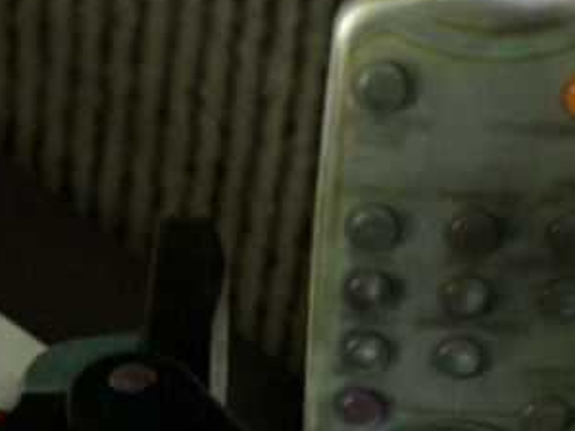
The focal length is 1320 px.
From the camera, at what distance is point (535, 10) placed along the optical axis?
0.171 m

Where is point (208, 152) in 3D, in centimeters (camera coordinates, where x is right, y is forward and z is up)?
(-1.3, 21.3, 1.0)

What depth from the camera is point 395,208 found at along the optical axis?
185mm

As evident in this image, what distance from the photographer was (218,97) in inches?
8.23

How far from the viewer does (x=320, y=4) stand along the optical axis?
0.660 feet

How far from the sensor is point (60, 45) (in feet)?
0.676

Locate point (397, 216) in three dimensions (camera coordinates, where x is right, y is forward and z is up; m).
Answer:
(0.015, 0.184, 0.000)

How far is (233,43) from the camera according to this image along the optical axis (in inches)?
8.09

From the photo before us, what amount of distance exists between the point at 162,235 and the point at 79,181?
6.5 cm

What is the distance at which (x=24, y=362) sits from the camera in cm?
18.9

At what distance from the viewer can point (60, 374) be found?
13.1 cm
